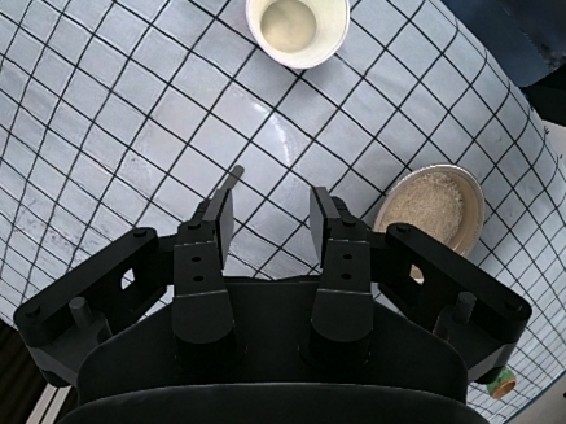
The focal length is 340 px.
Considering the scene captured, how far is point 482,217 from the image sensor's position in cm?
31.7

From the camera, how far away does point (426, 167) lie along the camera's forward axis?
29.0cm

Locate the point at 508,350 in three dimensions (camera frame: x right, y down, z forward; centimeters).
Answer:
(5.9, 3.6, 6.9)

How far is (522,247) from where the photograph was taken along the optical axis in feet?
1.299

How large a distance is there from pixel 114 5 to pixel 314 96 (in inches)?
8.42

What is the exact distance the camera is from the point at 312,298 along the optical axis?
0.081m

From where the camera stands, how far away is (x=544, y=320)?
0.476 metres

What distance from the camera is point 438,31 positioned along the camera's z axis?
27.6 centimetres

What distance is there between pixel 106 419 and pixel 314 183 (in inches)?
12.56

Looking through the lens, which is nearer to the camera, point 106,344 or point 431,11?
point 106,344

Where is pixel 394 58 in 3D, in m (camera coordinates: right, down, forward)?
(0.110, -0.144, 0.289)

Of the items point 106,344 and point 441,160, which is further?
point 441,160

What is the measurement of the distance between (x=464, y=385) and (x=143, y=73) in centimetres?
32.7

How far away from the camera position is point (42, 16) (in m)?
0.241

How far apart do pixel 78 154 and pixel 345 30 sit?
0.290 meters

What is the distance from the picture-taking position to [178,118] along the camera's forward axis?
30.2 centimetres
